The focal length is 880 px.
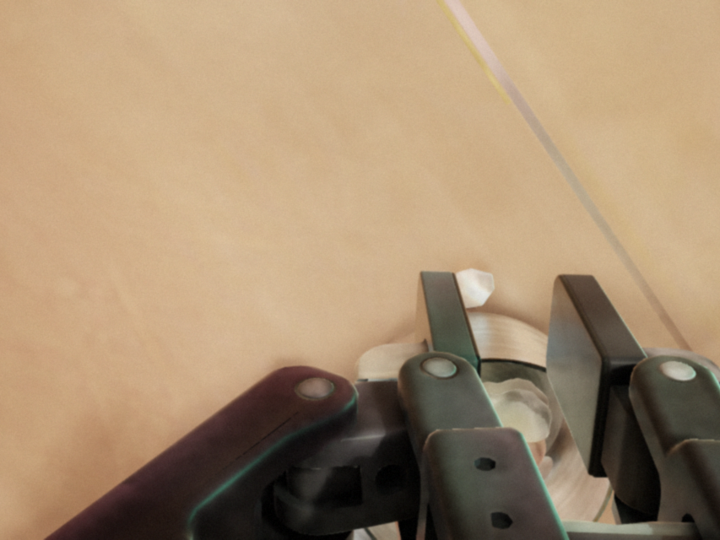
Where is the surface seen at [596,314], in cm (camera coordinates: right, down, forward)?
(4.0, 0.7, 14.9)

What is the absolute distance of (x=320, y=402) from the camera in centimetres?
11.7

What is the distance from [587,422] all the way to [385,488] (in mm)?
38

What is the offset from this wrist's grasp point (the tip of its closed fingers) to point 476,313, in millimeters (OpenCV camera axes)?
(1, 1, 43)

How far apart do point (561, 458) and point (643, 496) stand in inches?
4.11

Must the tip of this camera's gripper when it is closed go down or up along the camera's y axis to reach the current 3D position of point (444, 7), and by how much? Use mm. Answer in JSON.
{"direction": "up", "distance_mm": 66}

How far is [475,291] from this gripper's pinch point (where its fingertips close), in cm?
4.0

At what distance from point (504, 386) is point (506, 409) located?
11 mm

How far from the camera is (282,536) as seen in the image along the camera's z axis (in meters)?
0.126

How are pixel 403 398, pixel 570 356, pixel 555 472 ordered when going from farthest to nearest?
pixel 555 472 > pixel 570 356 > pixel 403 398

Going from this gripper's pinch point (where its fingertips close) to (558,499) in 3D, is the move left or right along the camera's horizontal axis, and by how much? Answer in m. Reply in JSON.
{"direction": "right", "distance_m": 0.023}

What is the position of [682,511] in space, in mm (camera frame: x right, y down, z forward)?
(37, 28, 102)

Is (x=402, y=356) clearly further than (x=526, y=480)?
Yes

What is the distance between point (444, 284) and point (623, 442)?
0.144 feet

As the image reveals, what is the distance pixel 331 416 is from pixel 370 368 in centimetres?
2.3

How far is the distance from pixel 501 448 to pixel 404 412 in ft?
0.079

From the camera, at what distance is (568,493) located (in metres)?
0.222

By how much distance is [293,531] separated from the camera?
12.7 cm

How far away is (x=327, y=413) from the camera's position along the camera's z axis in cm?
11.5

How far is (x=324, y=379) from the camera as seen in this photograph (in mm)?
122

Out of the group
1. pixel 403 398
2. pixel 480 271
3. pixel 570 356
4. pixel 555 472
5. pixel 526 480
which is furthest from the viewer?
pixel 555 472

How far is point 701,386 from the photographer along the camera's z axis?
12.2 cm

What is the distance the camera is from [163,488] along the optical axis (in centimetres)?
9.9

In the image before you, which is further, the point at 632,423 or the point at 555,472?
the point at 555,472

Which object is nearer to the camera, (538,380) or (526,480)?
(526,480)

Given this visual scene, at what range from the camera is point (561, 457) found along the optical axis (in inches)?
9.12

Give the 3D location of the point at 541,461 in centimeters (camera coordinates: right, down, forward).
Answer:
(4.5, 4.8, 22.1)
